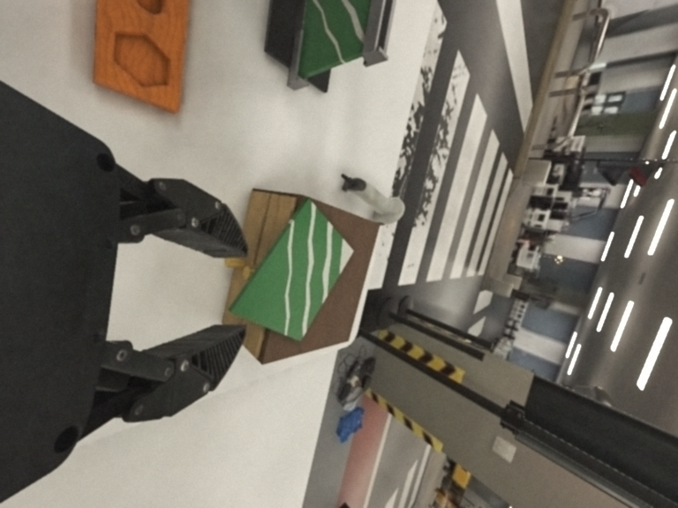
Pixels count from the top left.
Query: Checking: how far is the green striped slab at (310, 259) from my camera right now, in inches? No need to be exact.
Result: 12
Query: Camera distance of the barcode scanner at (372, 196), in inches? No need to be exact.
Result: 19
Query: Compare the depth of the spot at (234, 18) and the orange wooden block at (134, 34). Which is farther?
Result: spot at (234, 18)
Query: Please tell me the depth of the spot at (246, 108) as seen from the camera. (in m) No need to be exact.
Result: 0.33
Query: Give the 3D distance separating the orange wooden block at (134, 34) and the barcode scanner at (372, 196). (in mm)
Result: 380
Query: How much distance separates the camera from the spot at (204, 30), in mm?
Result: 278
